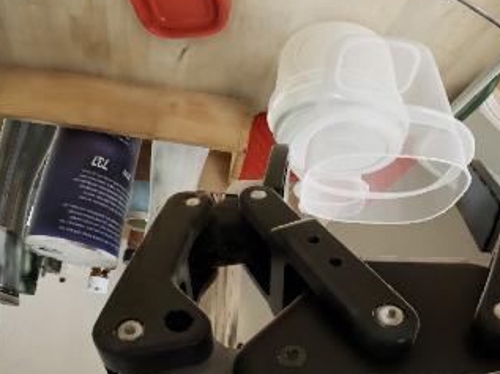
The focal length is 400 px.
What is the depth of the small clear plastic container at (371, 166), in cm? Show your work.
Actual span ≈ 8.2 cm
Edge pixels: (380, 36), (380, 224)
Span in the image = 224 - 36 = 188 px
Distance = focal length * actual span / span in the image = 400 * 8.2 / 188 = 17.4 cm
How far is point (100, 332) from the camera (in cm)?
6.6
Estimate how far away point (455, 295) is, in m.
0.09
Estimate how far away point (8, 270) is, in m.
0.26
